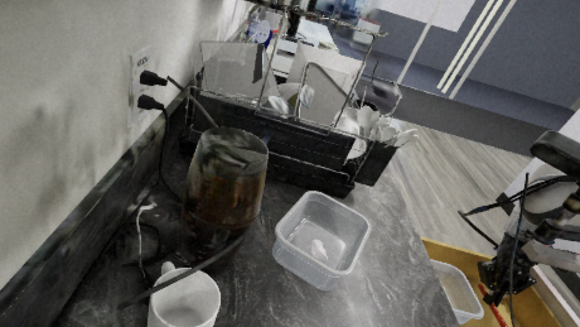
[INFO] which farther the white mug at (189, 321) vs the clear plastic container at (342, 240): the clear plastic container
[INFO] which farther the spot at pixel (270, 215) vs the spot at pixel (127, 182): the spot at pixel (270, 215)
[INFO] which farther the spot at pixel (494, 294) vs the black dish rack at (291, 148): the spot at pixel (494, 294)
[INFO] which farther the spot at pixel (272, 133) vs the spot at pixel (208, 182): the spot at pixel (272, 133)
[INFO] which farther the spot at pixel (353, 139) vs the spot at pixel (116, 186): the spot at pixel (353, 139)
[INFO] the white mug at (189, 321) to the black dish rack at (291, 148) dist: 16.3 inches
